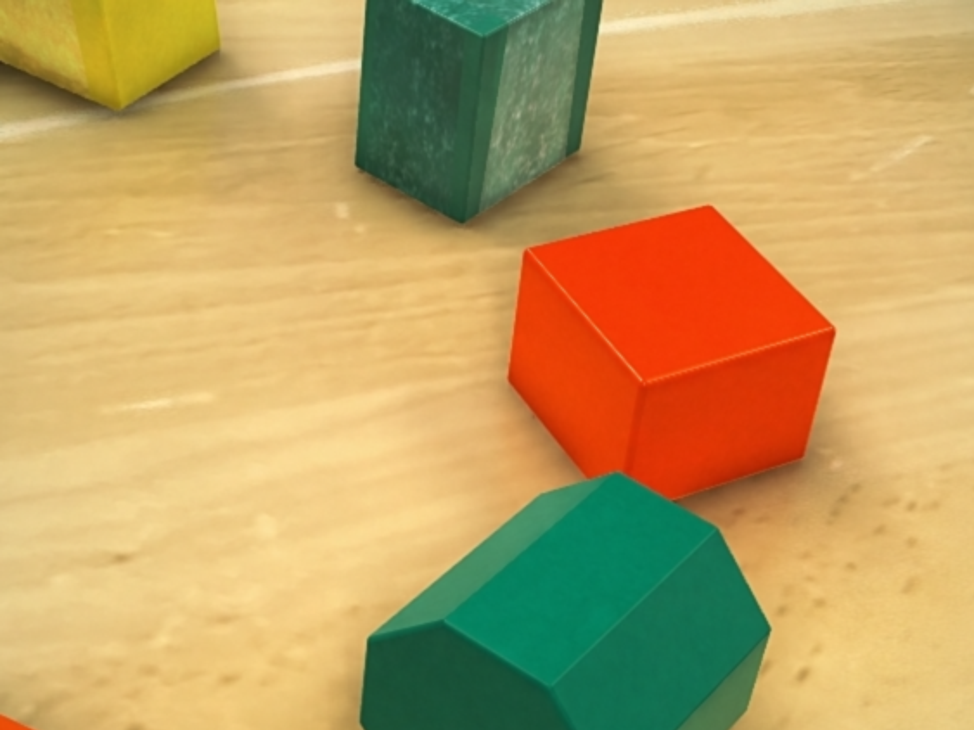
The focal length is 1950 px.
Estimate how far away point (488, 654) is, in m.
0.22
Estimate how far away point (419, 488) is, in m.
0.30
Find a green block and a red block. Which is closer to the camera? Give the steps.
Green block: at (661, 614), depth ≈ 23.5 cm
Red block: at (722, 329), depth ≈ 29.4 cm
Compare the depths: 23.5 < 29.4
Closer: green block
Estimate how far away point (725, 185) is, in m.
0.38
